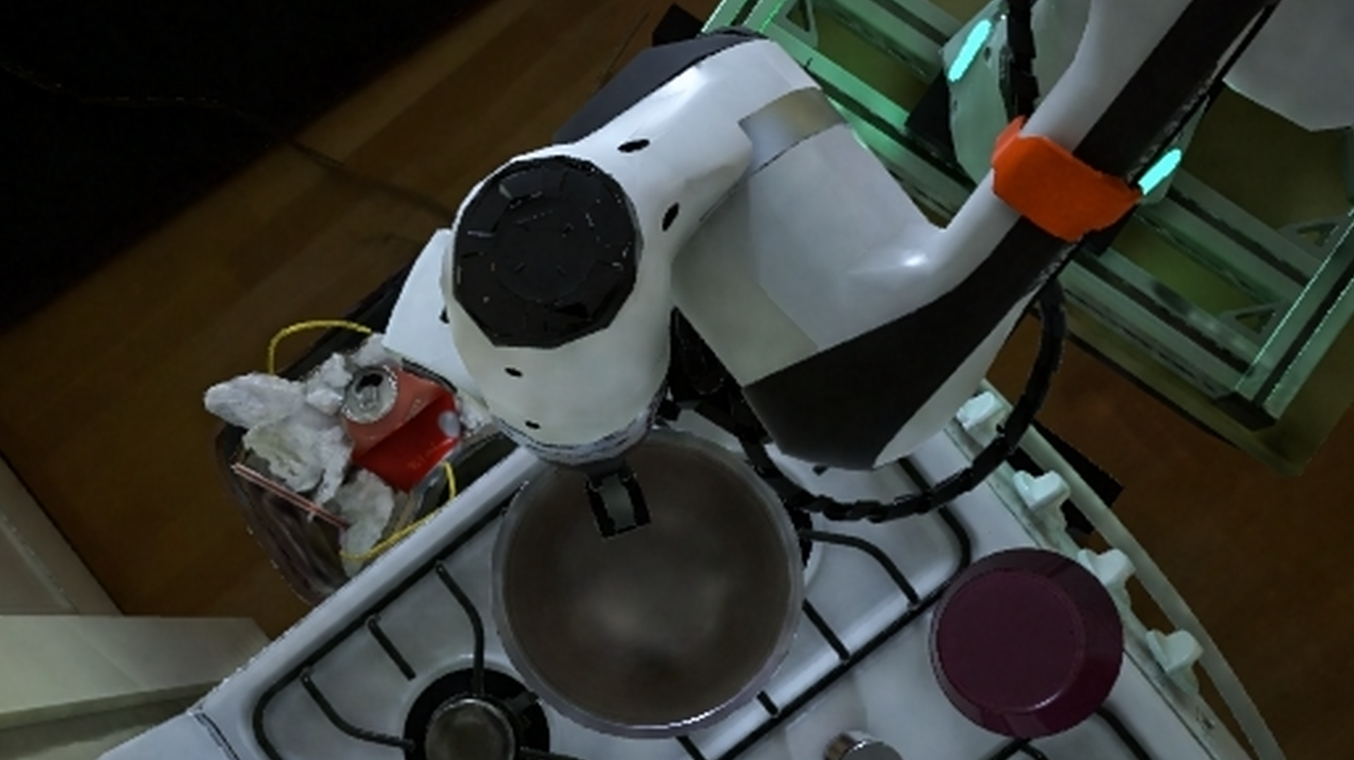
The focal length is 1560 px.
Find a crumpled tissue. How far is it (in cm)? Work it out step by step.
Position in the image: (277, 429)
Edge pixels: (235, 379), (341, 478)
Size in pixels = sqrt((341 - 235)**2 + (478 - 379)**2) = 145 px
Actual size ~ 11.9 cm
Depth = focal length * actual size / size in pixels = 1560 * 11.9 / 145 = 128.0 cm
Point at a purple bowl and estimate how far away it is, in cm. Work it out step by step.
Position in the image: (1034, 616)
Edge pixels: (957, 573), (1095, 712)
Size in pixels = sqrt((1095 - 957)**2 + (712 - 573)**2) = 196 px
Actual size ~ 12.0 cm
Depth = focal length * actual size / size in pixels = 1560 * 12.0 / 196 = 95.5 cm
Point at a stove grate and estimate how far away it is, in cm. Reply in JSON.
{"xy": [400, 587], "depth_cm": 105.0}
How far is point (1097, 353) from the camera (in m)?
1.23
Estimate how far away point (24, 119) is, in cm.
201.8
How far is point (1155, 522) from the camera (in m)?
1.92
